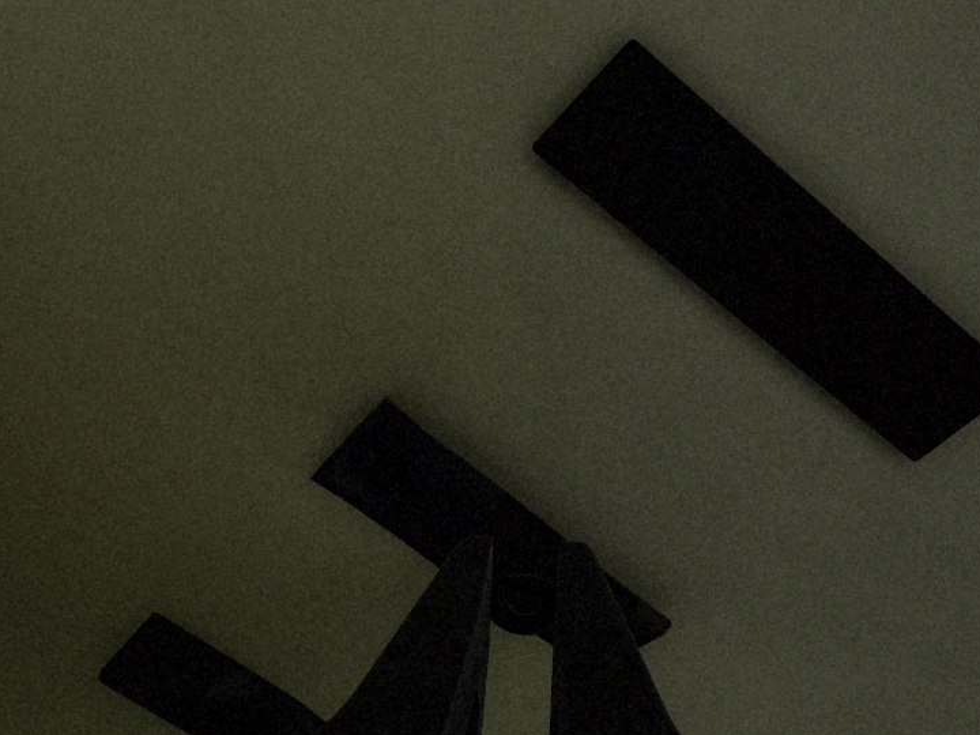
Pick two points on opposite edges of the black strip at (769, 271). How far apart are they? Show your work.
Physical size ≈ 1.5 cm
Edge pixels: (732, 314), (826, 208)
Size in the image = √((826 - 732)² + (314 - 208)²) = 142 px
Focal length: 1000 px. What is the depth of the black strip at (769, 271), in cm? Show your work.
Distance from the camera = focal length × physical size / size in the image = 1000 × 1.5 / 142 = 10.6 cm
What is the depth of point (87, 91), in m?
0.10
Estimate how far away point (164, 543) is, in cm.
12.8
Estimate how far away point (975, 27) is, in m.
0.10
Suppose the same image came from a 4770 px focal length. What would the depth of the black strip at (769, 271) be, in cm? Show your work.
Distance from the camera = focal length × physical size / size in the image = 4770 × 1.5 / 142 = 50.4 cm
